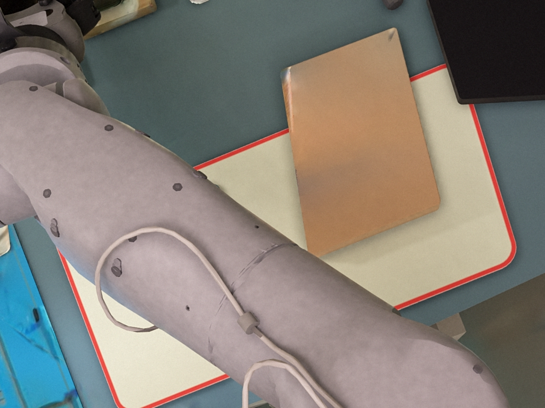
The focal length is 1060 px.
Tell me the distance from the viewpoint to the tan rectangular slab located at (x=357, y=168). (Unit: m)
about 1.007 m
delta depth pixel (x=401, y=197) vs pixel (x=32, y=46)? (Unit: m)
about 0.276 m
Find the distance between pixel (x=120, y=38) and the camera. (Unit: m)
about 1.099 m
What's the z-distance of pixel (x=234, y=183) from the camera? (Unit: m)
about 1.052 m
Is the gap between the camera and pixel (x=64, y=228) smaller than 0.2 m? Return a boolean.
false
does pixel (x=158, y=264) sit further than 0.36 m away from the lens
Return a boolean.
true
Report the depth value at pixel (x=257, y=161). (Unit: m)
about 1.054 m
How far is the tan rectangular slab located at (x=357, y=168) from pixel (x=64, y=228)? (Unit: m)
about 0.462 m
